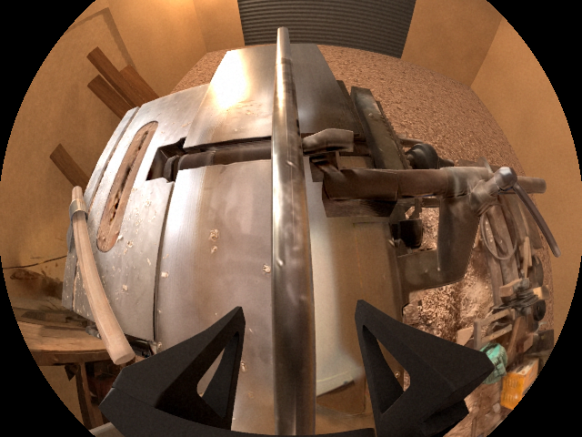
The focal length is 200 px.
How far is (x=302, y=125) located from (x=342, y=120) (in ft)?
0.278

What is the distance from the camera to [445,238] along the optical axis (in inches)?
8.53

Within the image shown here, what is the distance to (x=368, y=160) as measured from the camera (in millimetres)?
330

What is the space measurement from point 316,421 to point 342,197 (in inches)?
11.55

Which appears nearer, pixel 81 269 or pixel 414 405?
pixel 414 405

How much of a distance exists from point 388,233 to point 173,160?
16.86 inches

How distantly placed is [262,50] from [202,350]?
85.1cm

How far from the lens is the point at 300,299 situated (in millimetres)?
121

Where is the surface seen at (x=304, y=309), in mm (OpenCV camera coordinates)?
(8, 58, 120)

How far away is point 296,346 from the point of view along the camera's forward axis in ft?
0.355

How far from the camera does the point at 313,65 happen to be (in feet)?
1.611

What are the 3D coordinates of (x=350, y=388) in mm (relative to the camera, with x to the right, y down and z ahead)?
(77, 220, 189)

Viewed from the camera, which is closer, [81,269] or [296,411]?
[296,411]

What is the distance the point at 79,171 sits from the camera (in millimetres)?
923

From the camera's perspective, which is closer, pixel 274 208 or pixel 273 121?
pixel 274 208

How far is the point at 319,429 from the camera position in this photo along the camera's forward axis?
0.163m

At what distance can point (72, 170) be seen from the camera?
33.68 inches
